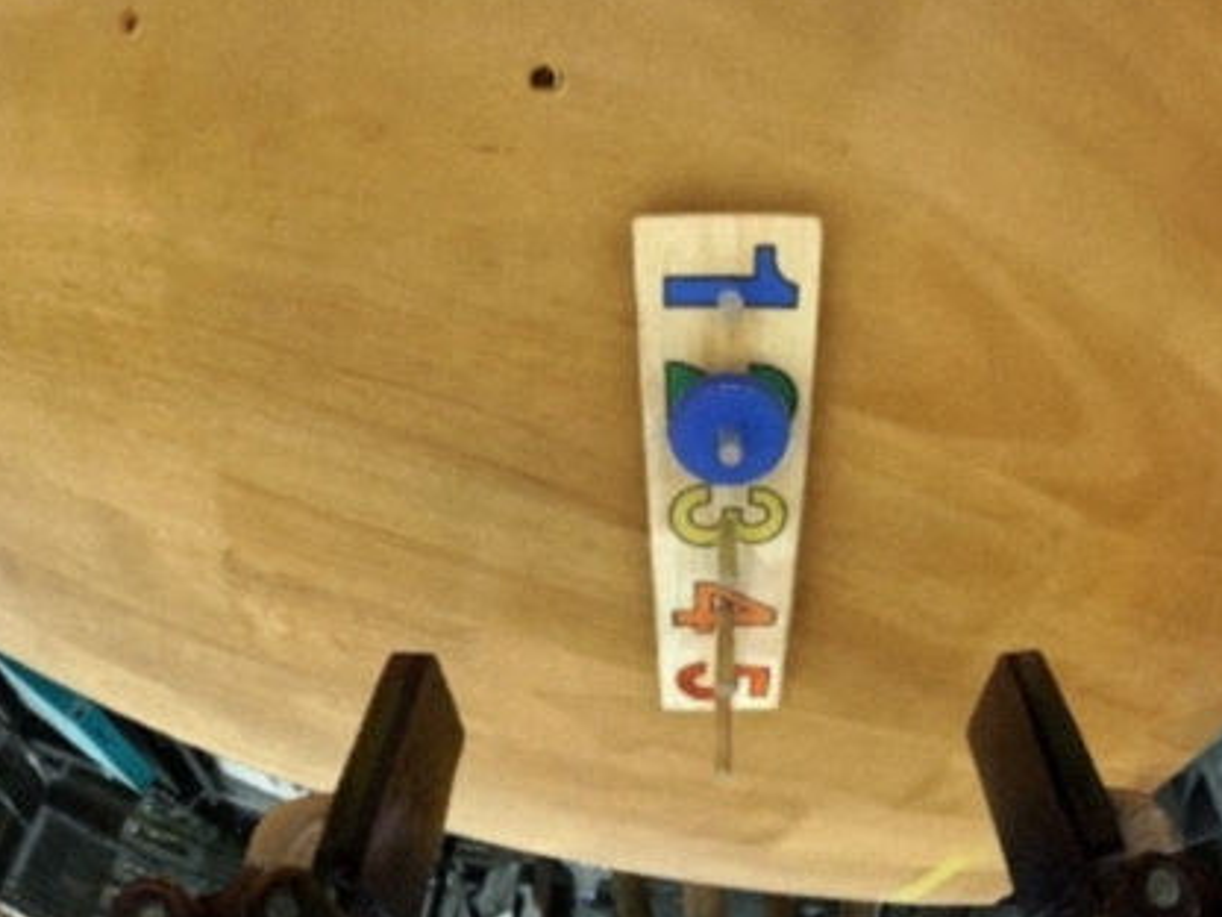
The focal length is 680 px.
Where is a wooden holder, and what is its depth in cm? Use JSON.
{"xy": [712, 307], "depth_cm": 19.0}
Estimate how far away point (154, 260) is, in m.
0.18
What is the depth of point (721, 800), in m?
0.38
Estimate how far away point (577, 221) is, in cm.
18.4
